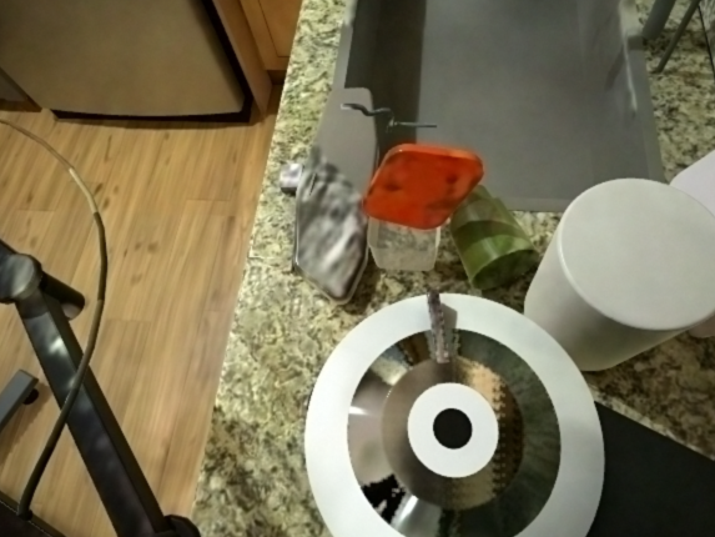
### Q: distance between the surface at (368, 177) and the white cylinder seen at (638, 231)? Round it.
12 inches

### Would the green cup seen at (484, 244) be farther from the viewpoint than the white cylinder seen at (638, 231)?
Yes

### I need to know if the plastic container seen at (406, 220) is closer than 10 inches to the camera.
No

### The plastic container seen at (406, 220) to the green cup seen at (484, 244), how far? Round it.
3 inches

